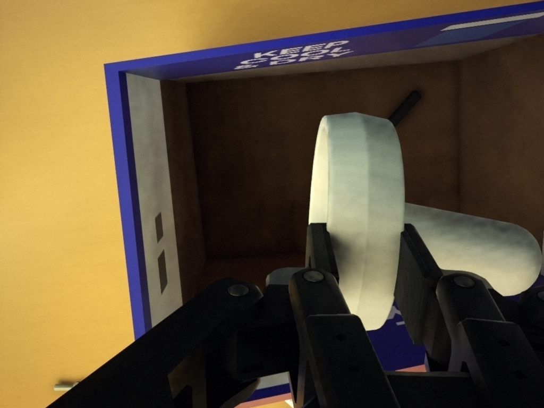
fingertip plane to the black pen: 267 millimeters.
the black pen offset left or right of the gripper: Right by 70 millimeters.
